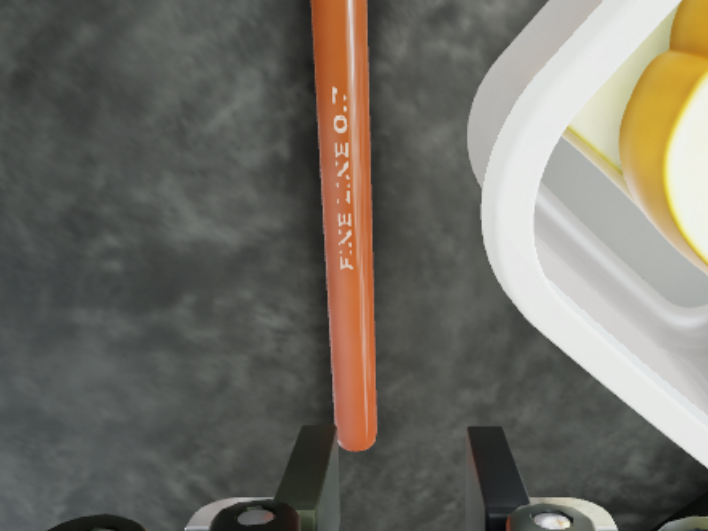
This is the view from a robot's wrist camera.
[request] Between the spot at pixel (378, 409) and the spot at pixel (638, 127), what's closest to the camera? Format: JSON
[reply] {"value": "spot at pixel (638, 127)"}
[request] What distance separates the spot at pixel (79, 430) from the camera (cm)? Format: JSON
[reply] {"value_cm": 20}
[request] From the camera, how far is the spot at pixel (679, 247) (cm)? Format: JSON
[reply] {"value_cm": 15}
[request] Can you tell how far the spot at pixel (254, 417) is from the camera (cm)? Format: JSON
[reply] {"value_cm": 20}
